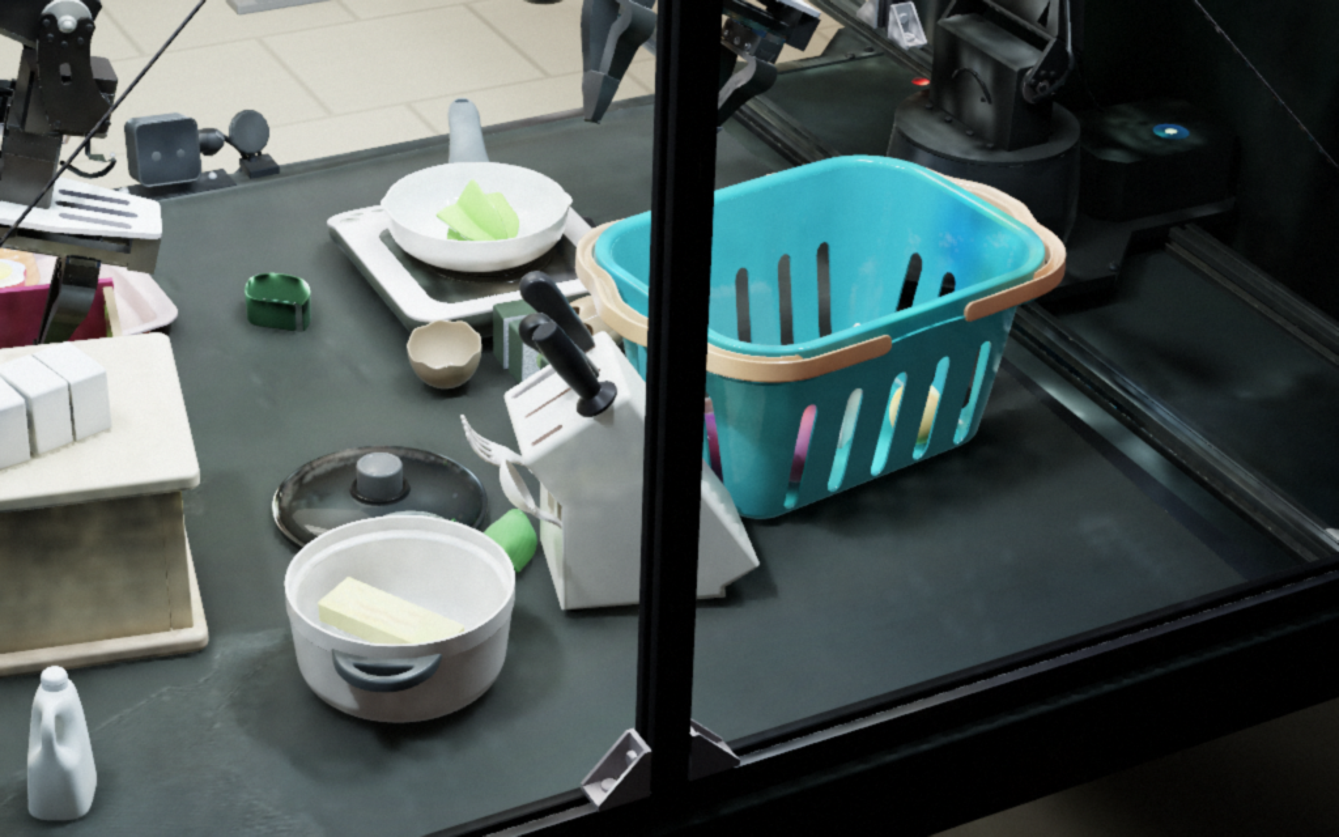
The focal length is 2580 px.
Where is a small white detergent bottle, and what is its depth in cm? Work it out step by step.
Position in the image: (54, 777)
Edge pixels: (62, 668), (62, 819)
Span in the image = 819 - 668 = 151 px
Real span ≈ 7.3 cm
Distance from the camera = focal length × real span / span in the image = 2580 × 7.3 / 151 = 124.7 cm
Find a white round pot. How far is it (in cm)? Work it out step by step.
Position in the image: (455, 553)
Edge pixels: (289, 616), (511, 616)
Span in the image = 511 - 289 = 222 px
Real span ≈ 11.0 cm
Distance from the camera = focal length × real span / span in the image = 2580 × 11.0 / 222 = 127.8 cm
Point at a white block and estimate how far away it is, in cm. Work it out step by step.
Position in the image: (86, 379)
Edge pixels: (59, 344), (102, 431)
Span in the image = √((102 - 59)² + (431 - 344)²) = 97 px
Real span ≈ 5.0 cm
Distance from the camera = focal length × real span / span in the image = 2580 × 5.0 / 97 = 133.0 cm
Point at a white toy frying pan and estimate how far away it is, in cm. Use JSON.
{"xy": [416, 236], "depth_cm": 161.2}
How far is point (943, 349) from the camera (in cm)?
145.9
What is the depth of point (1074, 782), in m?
1.41
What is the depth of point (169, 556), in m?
1.31
